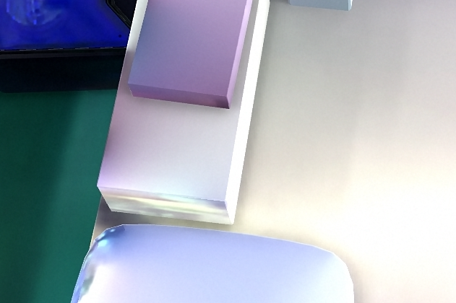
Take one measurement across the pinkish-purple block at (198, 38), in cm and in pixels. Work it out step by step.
Real size ≈ 7.2 cm
Endpoints: (141, 27), (242, 48)
Size in pixels = √((242 - 141)² + (48 - 27)²) = 103 px
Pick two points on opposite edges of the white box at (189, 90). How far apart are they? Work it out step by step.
Real size ≈ 9.8 cm
Endpoints: (120, 79), (253, 101)
Size in pixels = √((253 - 120)² + (101 - 79)²) = 135 px
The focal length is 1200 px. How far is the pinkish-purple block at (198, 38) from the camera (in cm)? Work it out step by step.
Depth = focal length × real size / size in pixels = 1200 × 7.2 / 103 = 83.9 cm
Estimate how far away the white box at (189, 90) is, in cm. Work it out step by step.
Depth = focal length × real size / size in pixels = 1200 × 9.8 / 135 = 87.1 cm
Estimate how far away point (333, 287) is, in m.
0.78
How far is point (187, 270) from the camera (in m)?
0.78
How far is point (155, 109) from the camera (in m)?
0.84
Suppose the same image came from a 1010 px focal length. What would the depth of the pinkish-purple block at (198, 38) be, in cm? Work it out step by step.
Depth = focal length × real size / size in pixels = 1010 × 7.2 / 103 = 70.6 cm
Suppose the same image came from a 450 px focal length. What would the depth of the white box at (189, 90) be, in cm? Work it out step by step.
Depth = focal length × real size / size in pixels = 450 × 9.8 / 135 = 32.7 cm
